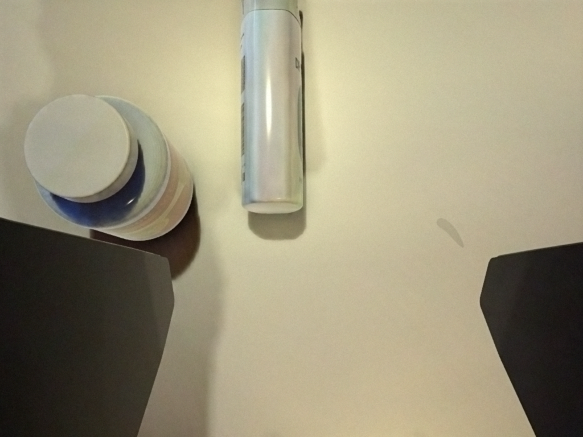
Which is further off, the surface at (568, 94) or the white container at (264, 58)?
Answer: surface at (568, 94)
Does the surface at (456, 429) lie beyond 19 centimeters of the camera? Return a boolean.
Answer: true
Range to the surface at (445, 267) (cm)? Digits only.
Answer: 30.7
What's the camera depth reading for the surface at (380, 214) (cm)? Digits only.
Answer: 31.0
